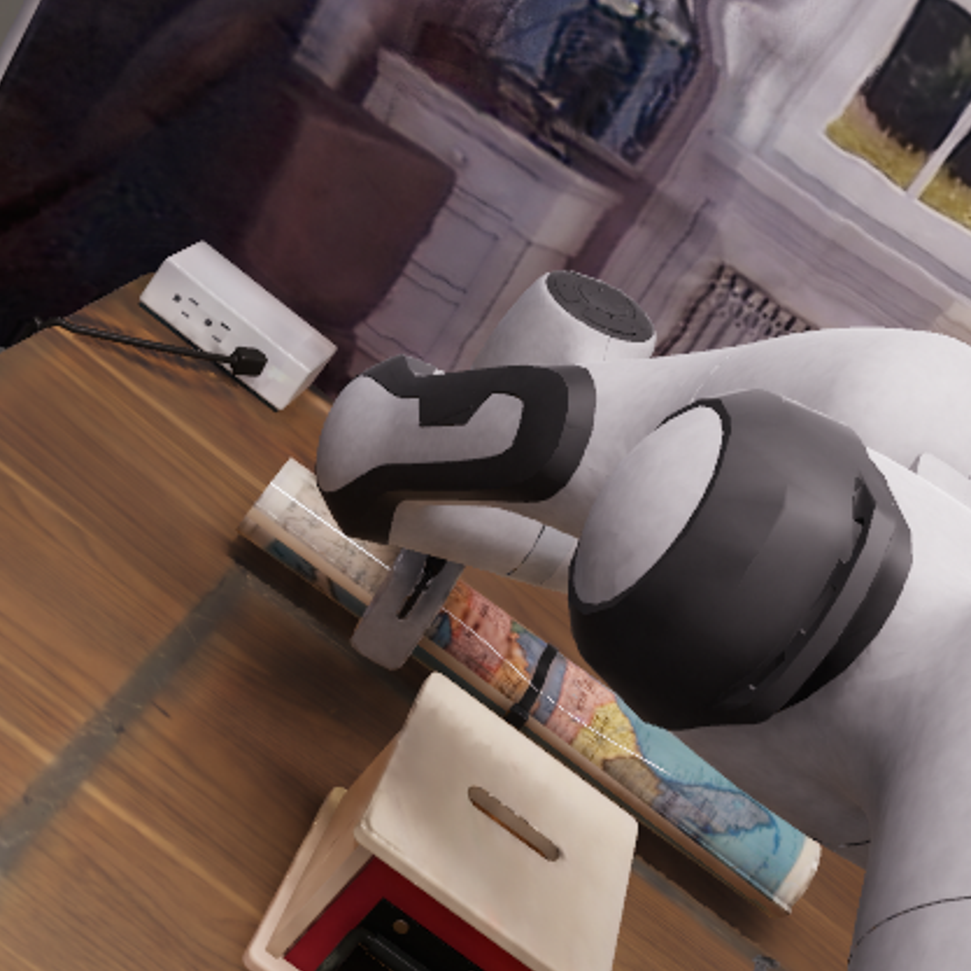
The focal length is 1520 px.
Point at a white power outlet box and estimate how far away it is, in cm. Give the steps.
Location: (231, 308)
Edges: (161, 265), (311, 383)
Span in the image = sqrt((311 - 161)**2 + (383 - 265)**2) = 191 px
Physical span ~ 14.7 cm
Distance = focal length * physical span / span in the image = 1520 * 14.7 / 191 = 117.0 cm
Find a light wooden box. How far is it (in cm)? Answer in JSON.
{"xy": [427, 795], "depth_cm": 76.8}
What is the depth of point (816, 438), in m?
0.416
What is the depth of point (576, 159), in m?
1.160
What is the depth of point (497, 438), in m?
0.655
